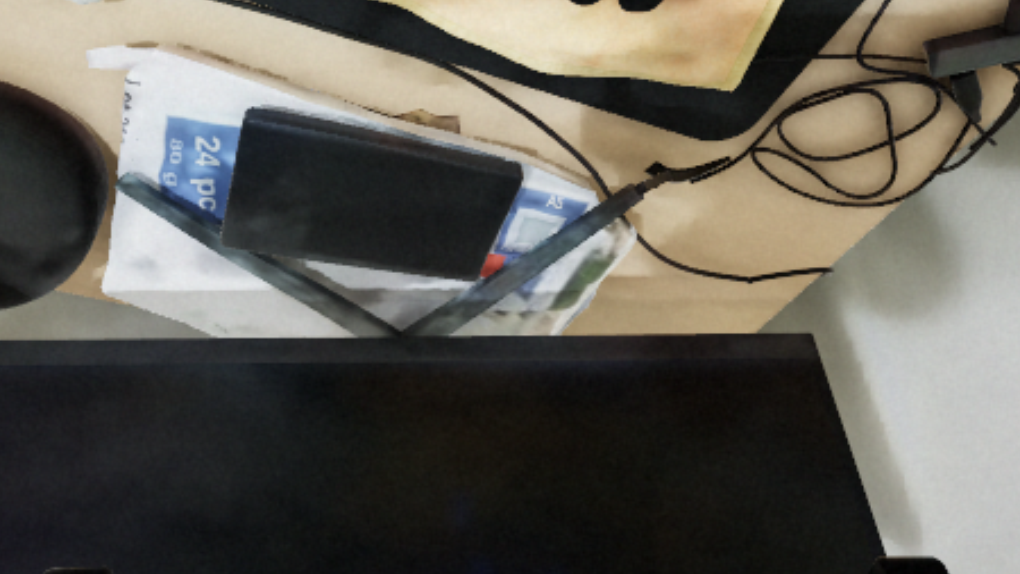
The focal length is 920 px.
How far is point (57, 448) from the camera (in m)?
0.507
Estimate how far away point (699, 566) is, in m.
0.462
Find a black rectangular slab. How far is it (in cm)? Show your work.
Pixel: (429, 212)
Edge pixels: (231, 175), (502, 224)
Size in pixels = sqrt((502 - 231)^2 + (224 - 175)^2) = 275 px
True size ≈ 16.7 cm
Depth = focal length * true size / size in pixels = 920 * 16.7 / 275 = 55.9 cm
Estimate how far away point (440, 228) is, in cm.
58.0
